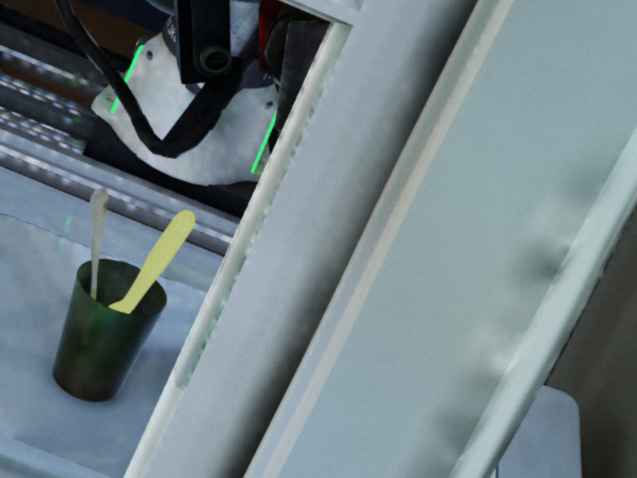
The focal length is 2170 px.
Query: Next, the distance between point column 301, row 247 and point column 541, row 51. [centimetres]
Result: about 16.8 centimetres
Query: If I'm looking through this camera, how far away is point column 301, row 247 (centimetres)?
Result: about 101.3 centimetres
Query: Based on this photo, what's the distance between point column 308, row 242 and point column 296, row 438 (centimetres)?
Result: about 9.1 centimetres
